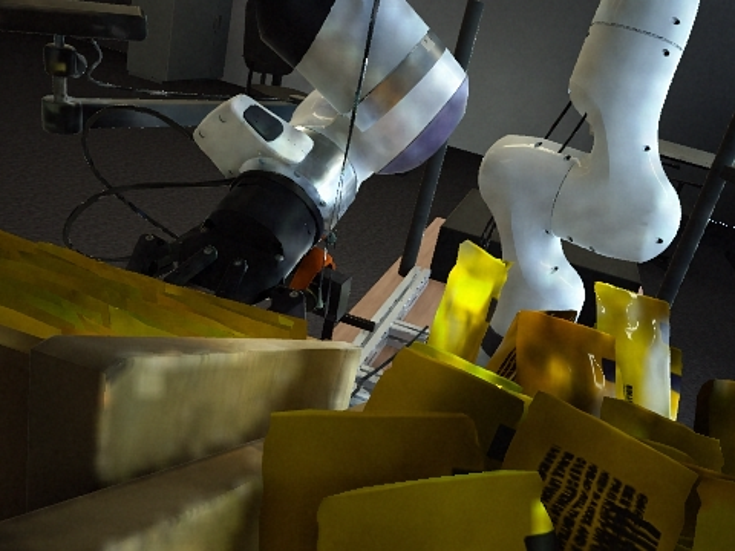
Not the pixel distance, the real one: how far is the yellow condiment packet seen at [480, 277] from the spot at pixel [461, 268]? 1.1 cm.
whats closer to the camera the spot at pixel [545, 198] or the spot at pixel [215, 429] The spot at pixel [215, 429].
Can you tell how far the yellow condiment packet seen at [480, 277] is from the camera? 14.8 cm.
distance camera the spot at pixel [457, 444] 8.2 cm.
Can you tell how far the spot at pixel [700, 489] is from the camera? 8.6 cm.
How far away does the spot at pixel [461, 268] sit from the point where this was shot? 13.9 cm.
